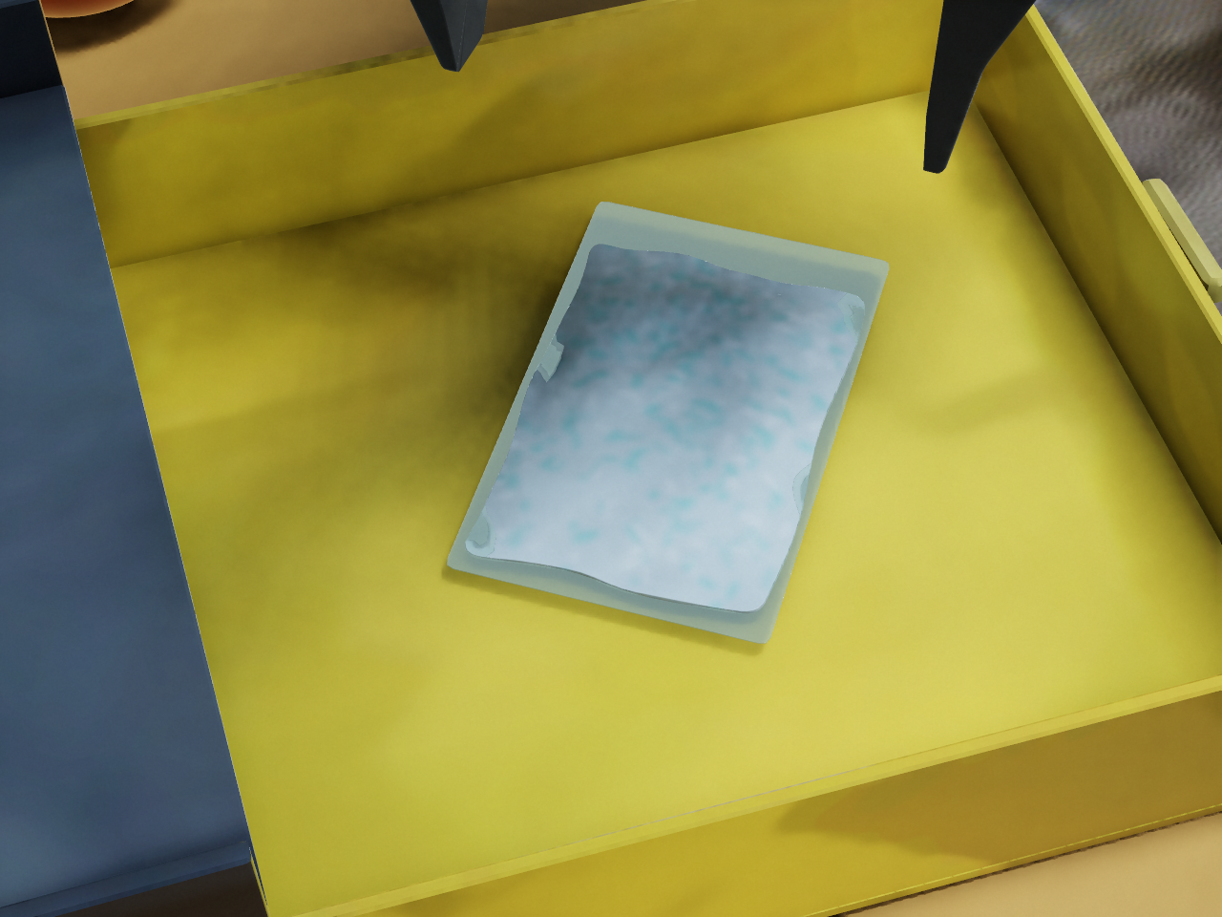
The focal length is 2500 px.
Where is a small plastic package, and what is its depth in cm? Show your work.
Position in the image: (726, 416)
Endpoints: (528, 369), (825, 465)
Size in pixels = sqrt((825 - 528)^2 + (465 - 369)^2) = 312 px
Physical size: about 6.6 cm
Depth = focal length * physical size / size in pixels = 2500 * 6.6 / 312 = 52.9 cm
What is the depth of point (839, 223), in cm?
55.3
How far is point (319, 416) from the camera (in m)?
0.523
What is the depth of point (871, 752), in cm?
47.1
